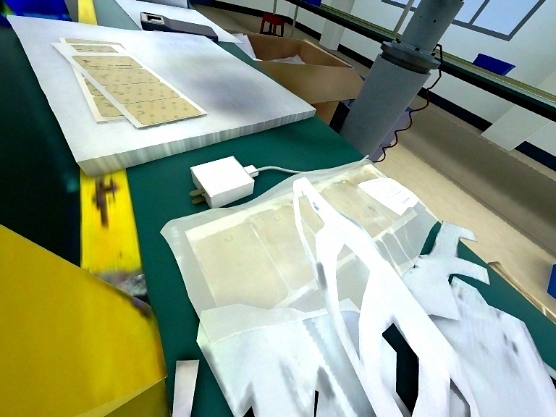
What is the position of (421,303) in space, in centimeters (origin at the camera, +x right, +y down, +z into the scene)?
(12.2, 8.1, 15.4)

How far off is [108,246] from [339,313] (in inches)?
7.36

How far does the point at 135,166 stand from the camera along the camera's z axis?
0.691 feet

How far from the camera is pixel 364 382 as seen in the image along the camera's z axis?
0.308 ft

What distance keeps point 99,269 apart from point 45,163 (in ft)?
0.495

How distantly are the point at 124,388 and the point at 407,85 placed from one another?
80.3cm

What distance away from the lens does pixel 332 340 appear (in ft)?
0.421

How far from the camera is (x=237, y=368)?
101mm

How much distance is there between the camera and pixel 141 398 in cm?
10.7

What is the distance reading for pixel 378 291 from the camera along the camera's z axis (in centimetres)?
13.3

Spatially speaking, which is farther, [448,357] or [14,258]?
[448,357]

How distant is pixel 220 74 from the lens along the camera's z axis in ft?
1.226

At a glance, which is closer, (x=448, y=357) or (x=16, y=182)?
(x=448, y=357)

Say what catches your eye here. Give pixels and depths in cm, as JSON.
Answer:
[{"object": "white scrap cutout", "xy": [444, 255], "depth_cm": 20.4}, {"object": "white power adapter", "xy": [214, 187], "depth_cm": 18.7}, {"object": "white foam board", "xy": [236, 103], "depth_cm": 31.1}]

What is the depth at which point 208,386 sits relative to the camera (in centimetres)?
11.6

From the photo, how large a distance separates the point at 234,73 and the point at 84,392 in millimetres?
492

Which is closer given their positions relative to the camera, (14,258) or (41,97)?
(14,258)

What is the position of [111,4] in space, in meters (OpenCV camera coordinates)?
(-0.536, -0.657, 0.585)
